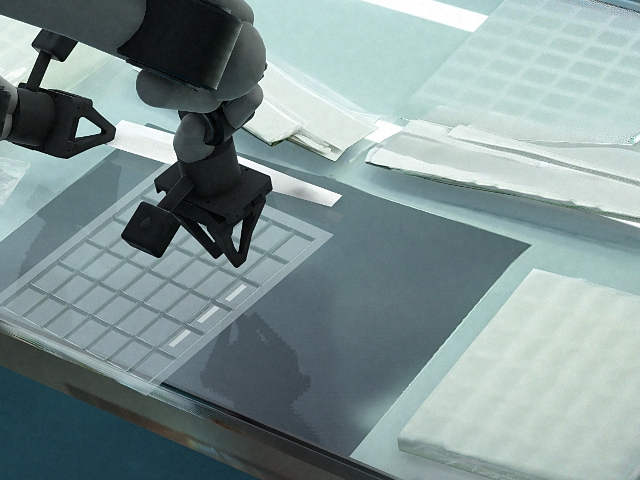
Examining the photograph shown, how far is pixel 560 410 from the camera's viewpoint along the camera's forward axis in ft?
7.188

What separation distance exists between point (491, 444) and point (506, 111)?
0.514 metres

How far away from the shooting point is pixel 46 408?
346.7cm

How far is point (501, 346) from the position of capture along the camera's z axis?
7.445 ft

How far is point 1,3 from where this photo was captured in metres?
1.928

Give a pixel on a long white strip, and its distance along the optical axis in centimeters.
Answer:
(128, 135), 263.4 centimeters

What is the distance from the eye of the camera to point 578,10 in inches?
106.21

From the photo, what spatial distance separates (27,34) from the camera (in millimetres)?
2746

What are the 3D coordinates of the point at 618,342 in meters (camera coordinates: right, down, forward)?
(0.276, 0.095, 2.249)

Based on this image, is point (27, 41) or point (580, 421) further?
point (27, 41)

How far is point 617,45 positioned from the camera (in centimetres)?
263.7

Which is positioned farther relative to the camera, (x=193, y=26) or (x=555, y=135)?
(x=555, y=135)

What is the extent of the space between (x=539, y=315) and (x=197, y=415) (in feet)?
1.111

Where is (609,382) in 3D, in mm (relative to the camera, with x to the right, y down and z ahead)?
(263, 129, 2210)

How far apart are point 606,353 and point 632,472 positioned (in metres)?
0.157

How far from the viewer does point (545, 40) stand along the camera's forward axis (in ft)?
8.737

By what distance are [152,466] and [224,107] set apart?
1.196 m

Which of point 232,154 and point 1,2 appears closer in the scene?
point 1,2
